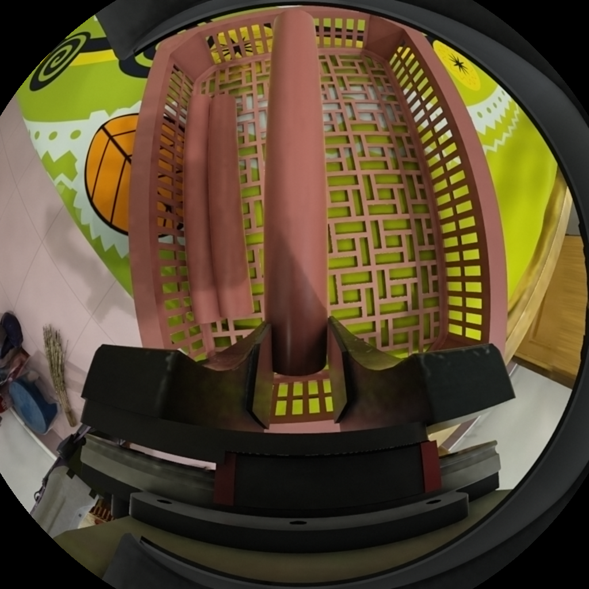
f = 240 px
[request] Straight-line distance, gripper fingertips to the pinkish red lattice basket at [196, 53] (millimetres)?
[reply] 375
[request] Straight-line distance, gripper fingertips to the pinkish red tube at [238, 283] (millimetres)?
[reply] 99
